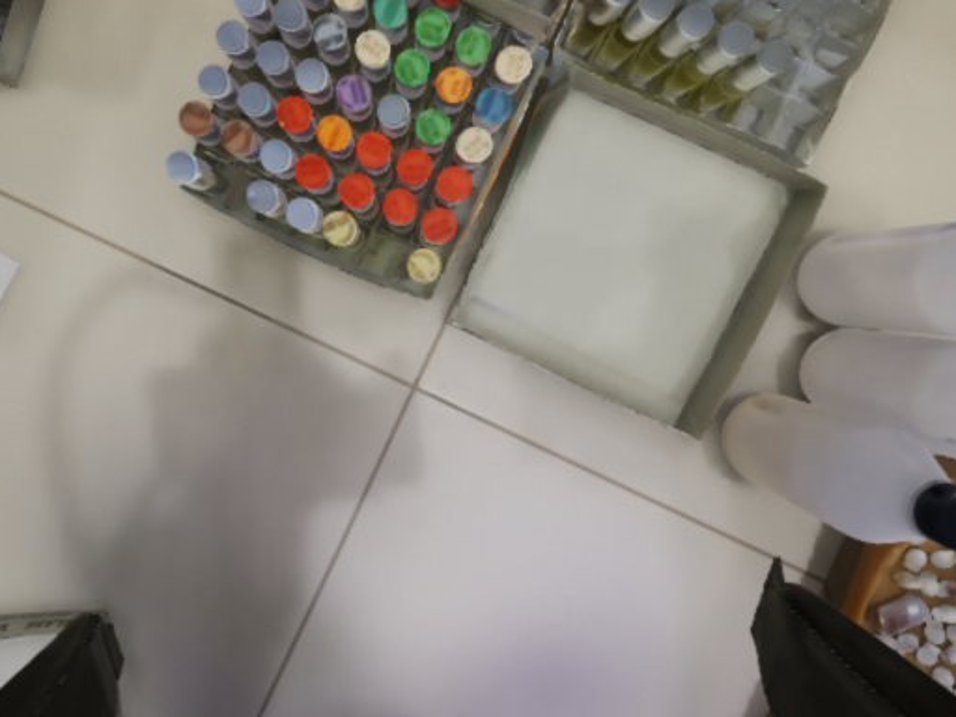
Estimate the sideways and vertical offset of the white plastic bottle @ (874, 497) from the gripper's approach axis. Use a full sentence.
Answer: To line the gripper up with the white plastic bottle @ (874, 497) in its own frame, it should move 0.191m to the right and 0.115m down.
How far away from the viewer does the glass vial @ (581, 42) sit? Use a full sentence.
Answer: The distance between the lens and the glass vial @ (581, 42) is 0.363m.
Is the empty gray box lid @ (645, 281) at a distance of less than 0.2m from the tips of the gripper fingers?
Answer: No.
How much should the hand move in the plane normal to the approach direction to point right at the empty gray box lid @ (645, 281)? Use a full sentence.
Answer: The alignment correction needed for the empty gray box lid @ (645, 281) in the end effector's frame is 0.138m to the right and 0.087m down.
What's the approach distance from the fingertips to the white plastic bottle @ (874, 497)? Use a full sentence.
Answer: In the pointing direction, the distance still to close between the jaws and the white plastic bottle @ (874, 497) is 0.148m.
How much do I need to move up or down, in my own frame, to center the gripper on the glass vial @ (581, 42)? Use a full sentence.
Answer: The up/down offset of the glass vial @ (581, 42) from the tool axis, in the gripper's frame, is 0.035m up.
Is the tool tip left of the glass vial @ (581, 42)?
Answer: Yes.
